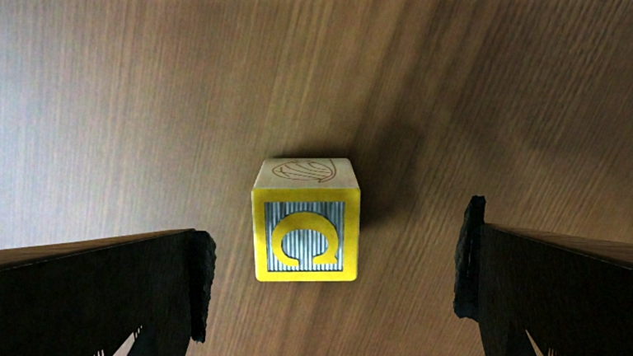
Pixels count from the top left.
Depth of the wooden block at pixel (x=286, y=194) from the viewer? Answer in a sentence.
Measured from the camera, the wooden block at pixel (x=286, y=194) is 10.4 cm away.
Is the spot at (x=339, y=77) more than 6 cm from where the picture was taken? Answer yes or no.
yes
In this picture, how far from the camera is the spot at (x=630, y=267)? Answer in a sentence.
Measured from the camera, the spot at (x=630, y=267) is 3.7 cm away.
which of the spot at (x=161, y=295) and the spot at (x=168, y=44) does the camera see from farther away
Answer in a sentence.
Of the spot at (x=161, y=295) and the spot at (x=168, y=44), the one sitting further away is the spot at (x=168, y=44).
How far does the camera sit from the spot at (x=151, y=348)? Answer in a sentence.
The z-distance from the camera to the spot at (x=151, y=348) is 7.2 cm.
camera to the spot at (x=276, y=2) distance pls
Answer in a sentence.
The camera depth at the spot at (x=276, y=2) is 11.7 cm.
